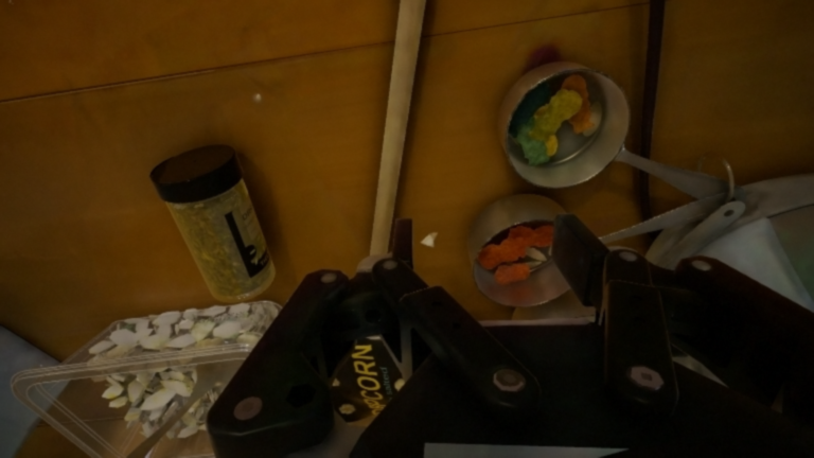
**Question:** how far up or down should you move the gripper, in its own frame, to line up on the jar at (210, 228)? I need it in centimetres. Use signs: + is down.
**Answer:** 1.8

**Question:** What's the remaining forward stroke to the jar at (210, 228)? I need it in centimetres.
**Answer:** 4.1

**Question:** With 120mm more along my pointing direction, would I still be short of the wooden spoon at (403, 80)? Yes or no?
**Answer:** No

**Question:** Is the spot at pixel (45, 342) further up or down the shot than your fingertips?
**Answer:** Down

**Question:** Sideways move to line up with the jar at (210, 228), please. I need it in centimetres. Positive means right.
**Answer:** -13.9

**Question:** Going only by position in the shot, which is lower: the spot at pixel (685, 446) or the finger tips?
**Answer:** The spot at pixel (685, 446)

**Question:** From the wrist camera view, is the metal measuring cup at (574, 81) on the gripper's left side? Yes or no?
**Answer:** No

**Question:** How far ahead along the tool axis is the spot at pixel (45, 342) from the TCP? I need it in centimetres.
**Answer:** 10.5

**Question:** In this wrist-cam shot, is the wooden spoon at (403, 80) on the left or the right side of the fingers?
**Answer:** left

